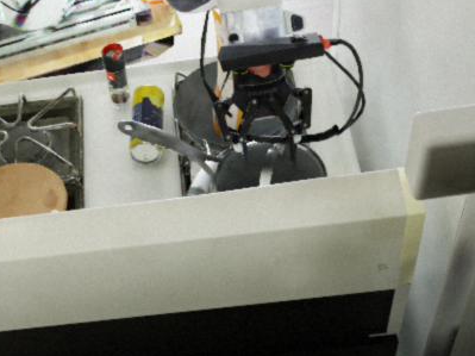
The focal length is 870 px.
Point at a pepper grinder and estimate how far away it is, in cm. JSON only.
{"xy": [116, 61], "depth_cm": 151.8}
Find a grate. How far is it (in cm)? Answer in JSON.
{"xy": [74, 94], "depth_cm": 161.9}
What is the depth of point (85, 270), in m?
1.12
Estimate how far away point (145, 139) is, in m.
1.34
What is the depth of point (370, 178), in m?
1.07
